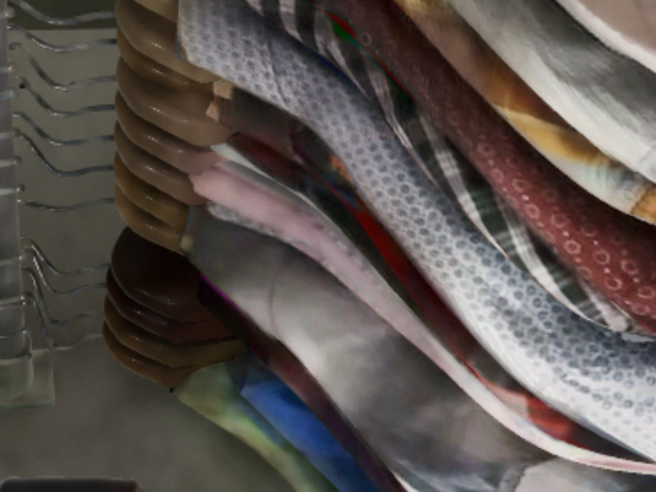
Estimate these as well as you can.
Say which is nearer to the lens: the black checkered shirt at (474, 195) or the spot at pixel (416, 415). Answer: black checkered shirt at (474, 195)
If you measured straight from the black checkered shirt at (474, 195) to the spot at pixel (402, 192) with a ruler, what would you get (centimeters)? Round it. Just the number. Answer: 4
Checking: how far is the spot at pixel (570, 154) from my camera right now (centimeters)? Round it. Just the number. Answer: 49
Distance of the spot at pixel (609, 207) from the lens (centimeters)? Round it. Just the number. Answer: 50
